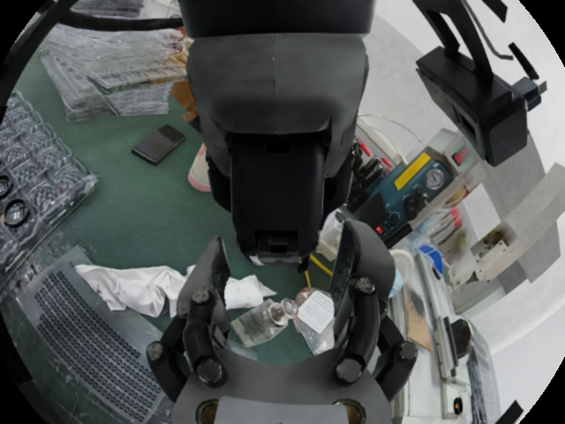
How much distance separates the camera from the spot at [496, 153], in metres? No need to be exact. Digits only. 0.06
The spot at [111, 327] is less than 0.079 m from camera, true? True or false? false
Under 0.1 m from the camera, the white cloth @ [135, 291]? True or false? false
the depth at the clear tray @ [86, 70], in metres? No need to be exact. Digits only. 0.25
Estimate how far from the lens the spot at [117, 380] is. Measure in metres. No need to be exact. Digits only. 0.15
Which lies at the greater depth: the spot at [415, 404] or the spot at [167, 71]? spot at [167, 71]
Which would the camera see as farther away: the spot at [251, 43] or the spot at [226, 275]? spot at [226, 275]
